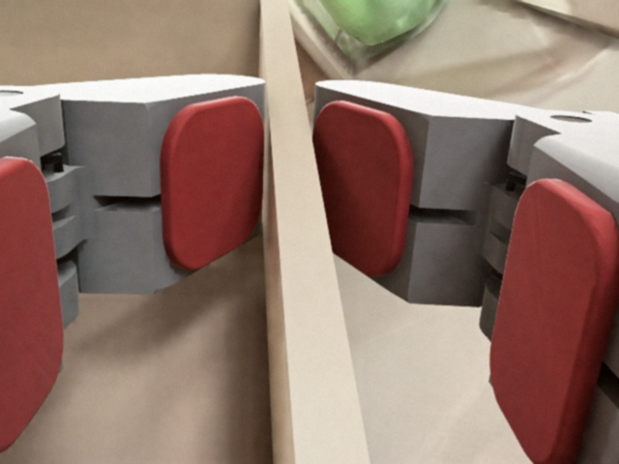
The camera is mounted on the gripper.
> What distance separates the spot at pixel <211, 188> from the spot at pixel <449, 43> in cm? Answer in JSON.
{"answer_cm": 30.8}
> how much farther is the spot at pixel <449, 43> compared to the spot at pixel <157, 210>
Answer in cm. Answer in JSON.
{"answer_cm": 27.6}
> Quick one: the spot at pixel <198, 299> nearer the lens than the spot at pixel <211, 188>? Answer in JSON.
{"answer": false}
